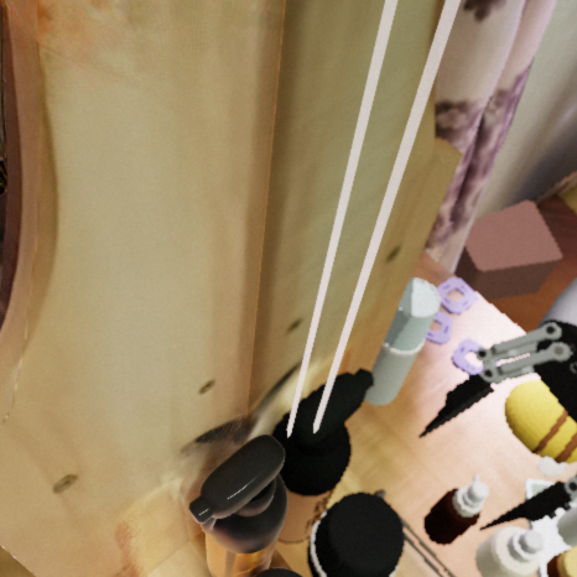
Question: Given 70 cm, is the orange black pump bottle at pixel <240, 528> nearer the camera than that?
Answer: yes

Question: Where along the depth axis is point <507, 78>, counting from the camera?
Answer: 12.0 cm

Question: is point <557, 183> behind point <191, 457> depth-wise
Answer: no

Question: How far is point <40, 565> from where the picture was taken?
Answer: 30.5 cm

Question: What's the depth of point <315, 279> in this frame?
Answer: 21.9 cm

Question: Point <565, 495> nearer to the lens than point <84, 48>?
Answer: no

Question: How far apart are point <507, 78> and the orange black pump bottle at pixel <240, 528> in real space, point to point?
Answer: 28.8 cm

Question: If you stretched a string from point <84, 48> straight to point <557, 183>, how long would it be?
Answer: 10.1 cm

